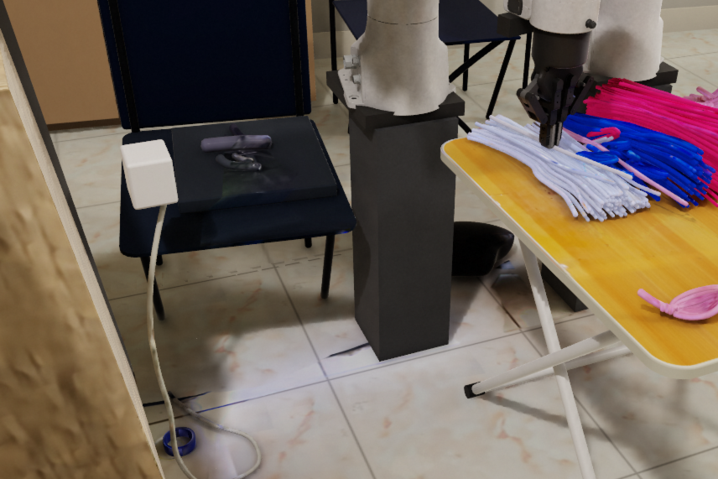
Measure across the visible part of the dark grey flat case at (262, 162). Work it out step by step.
Real span: about 26.1 cm
Edge pixels: (175, 171), (325, 156)
Span in pixels = sqrt((325 - 175)^2 + (171 - 156)^2) = 151 px
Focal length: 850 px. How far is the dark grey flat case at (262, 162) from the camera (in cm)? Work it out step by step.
Depth = focal length * real span / span in pixels = 850 * 26.1 / 151 = 146.9 cm
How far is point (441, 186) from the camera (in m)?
1.434
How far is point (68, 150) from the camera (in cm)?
228.9
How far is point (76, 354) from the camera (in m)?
0.973
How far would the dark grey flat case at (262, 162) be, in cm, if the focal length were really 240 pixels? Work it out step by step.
Depth = focal length * real span / span in pixels = 240 * 26.1 / 151 = 41.5 cm
